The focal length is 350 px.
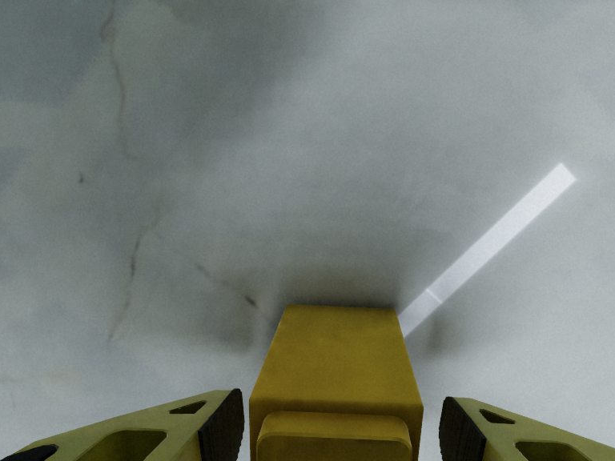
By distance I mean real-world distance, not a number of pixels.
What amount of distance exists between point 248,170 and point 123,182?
0.03 meters

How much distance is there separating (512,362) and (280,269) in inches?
2.90

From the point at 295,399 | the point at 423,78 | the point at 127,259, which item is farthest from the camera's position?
the point at 127,259

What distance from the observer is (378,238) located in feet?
0.31

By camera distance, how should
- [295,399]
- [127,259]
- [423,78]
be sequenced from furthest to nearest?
1. [127,259]
2. [423,78]
3. [295,399]

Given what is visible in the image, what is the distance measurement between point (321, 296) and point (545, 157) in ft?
0.23

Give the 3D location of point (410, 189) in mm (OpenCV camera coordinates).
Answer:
(27, -11, 90)

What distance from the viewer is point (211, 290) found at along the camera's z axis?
4.06 inches

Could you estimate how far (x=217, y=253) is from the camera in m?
0.10

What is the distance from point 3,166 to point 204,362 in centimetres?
7.6

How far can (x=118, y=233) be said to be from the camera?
10.2 centimetres

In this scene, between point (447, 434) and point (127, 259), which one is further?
point (127, 259)

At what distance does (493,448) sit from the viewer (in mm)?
58

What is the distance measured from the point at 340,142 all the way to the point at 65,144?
7.2 cm

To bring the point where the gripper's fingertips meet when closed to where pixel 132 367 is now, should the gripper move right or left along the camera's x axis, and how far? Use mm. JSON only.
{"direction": "left", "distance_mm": 62}

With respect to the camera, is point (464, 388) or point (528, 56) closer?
point (528, 56)

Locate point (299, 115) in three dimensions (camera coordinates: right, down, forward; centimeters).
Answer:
(-0.2, -2.9, 8.9)

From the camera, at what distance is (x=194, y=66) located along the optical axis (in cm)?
8.9

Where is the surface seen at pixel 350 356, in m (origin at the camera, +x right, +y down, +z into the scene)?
(0.010, 0.027, 0.075)

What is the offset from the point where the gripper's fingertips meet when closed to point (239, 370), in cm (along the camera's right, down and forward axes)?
(-2.9, -0.1, 1.8)

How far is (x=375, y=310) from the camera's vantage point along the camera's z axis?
9.6 cm

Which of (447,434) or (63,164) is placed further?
(63,164)

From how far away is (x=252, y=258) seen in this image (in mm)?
99

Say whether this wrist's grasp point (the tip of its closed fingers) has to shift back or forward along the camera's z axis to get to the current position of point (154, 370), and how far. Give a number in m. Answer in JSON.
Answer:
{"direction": "forward", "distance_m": 0.021}

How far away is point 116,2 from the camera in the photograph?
8.8 centimetres

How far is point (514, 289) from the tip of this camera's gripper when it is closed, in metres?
0.06

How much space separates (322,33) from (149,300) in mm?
86
